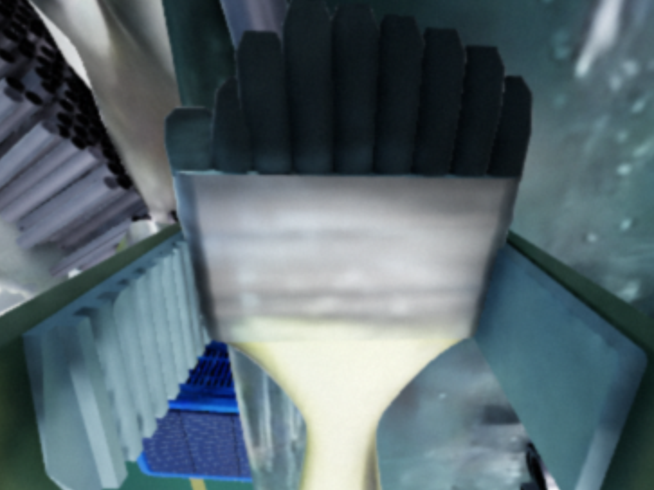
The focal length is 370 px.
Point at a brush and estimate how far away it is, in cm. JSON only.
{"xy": [307, 191], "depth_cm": 6.0}
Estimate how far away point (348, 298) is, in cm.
7.1
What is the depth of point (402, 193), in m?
0.061
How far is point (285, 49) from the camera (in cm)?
5.5
